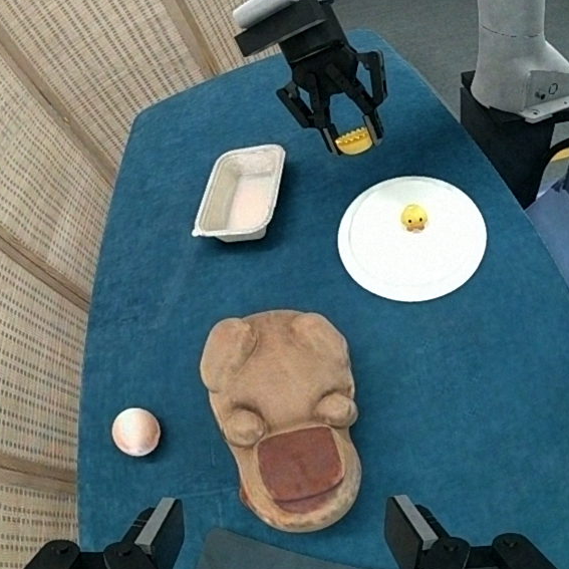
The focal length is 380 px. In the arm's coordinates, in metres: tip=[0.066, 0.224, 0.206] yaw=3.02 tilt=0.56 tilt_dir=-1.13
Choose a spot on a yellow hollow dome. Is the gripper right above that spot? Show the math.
Yellow hollow dome: pixel (354, 144)
Where the gripper would land: (347, 498)
Gap right in the picture ≈ 0.050 m
Gap up in the picture ≈ 0.350 m
Picture right, in the arm's axes = (cos(yaw), sin(yaw)) = (cos(3.02), sin(3.02)) = (-0.993, 0.121)
Picture up, in the arm's axes = (-sin(yaw), cos(yaw)) = (-0.121, -0.993)
Move = gap right × picture right + gap up × picture up = 0.050 × (-0.993, 0.121) + 0.350 × (-0.121, -0.993) = (-0.092, -0.341) m
New position = tip + move = (0.066, 0.224) + (-0.092, -0.341) = (-0.026, -0.117) m
Distance to move = √((-0.092)² + (-0.341)²) = 0.353 m
Lined up (within 0.02 m)? 0.353 ≥ 0.02, so no
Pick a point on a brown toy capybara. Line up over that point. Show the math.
Brown toy capybara: pixel (298, 386)
Where the gripper would land: (347, 498)
Gap right in the picture ≈ -0.032 m
Gap up in the picture ≈ 0.096 m
Picture right, in the arm's axes = (cos(yaw), sin(yaw)) = (cos(3.02), sin(3.02)) = (-0.993, 0.121)
Picture up, in the arm's axes = (-sin(yaw), cos(yaw)) = (-0.121, -0.993)
Move = gap right × picture right + gap up × picture up = -0.032 × (-0.993, 0.121) + 0.096 × (-0.121, -0.993) = (0.020, -0.099) m
New position = tip + move = (0.066, 0.224) + (0.020, -0.099) = (0.086, 0.125) m
Distance to move = √(0.020² + (-0.099)²) = 0.101 m
Lined up already (within 0.02 m)? 0.101 ≥ 0.02, so no
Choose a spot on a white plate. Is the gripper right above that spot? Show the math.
White plate: pixel (454, 214)
Where the gripper would land: (347, 498)
Gap right in the picture ≈ 0.162 m
Gap up in the picture ≈ 0.317 m
Picture right, in the arm's axes = (cos(yaw), sin(yaw)) = (cos(3.02), sin(3.02)) = (-0.993, 0.121)
Picture up, in the arm's axes = (-sin(yaw), cos(yaw)) = (-0.121, -0.993)
Move = gap right × picture right + gap up × picture up = 0.162 × (-0.993, 0.121) + 0.317 × (-0.121, -0.993) = (-0.199, -0.295) m
New position = tip + move = (0.066, 0.224) + (-0.199, -0.295) = (-0.133, -0.071) m
Distance to move = √((-0.199)² + (-0.295)²) = 0.356 m
Lined up (within 0.02 m)? 0.356 ≥ 0.02, so no
